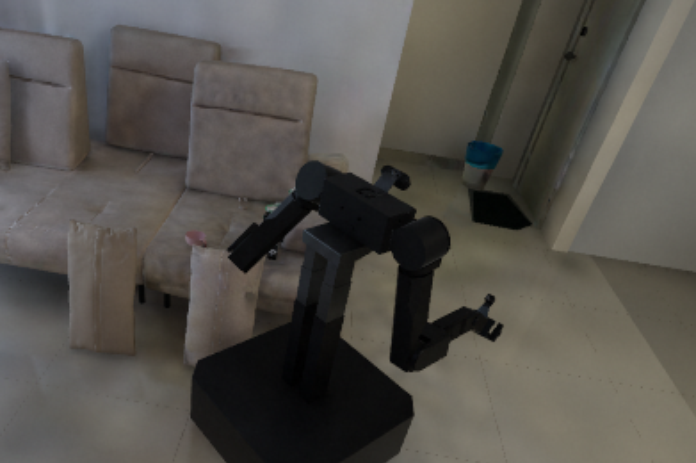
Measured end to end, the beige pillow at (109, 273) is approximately 0.51 m.
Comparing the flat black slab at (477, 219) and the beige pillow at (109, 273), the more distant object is the flat black slab.
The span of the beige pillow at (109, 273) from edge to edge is 0.26 m.
